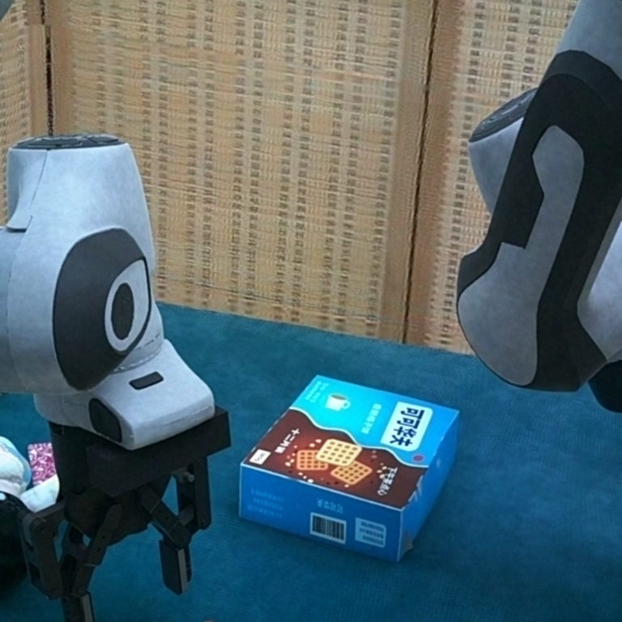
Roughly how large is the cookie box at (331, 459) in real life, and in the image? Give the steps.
Real size ≈ 15.8 cm
Opposite edges: (261, 439), (440, 490)
Size in the image = sqrt((440 - 261)^2 + (490 - 439)^2) = 186 px
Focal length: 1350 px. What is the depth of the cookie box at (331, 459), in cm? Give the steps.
Depth = focal length * real size / size in the image = 1350 * 15.8 / 186 = 114.7 cm
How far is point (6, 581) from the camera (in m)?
1.018
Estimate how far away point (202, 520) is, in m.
0.958
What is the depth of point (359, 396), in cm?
121.5
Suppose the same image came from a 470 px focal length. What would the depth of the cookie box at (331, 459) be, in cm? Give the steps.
Depth = focal length * real size / size in the image = 470 * 15.8 / 186 = 39.9 cm
